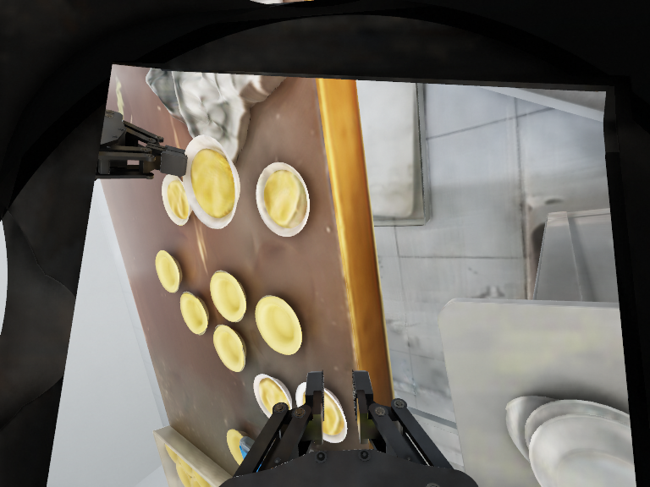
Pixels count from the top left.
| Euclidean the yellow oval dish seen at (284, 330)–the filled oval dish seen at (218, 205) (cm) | 19.0 |
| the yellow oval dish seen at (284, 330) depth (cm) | 36.8 |
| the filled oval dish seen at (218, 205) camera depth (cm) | 24.3 |
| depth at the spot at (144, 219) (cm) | 54.7 |
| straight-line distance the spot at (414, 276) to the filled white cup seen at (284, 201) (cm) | 92.7 |
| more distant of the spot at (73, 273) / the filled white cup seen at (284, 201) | filled white cup seen at (284, 201) |
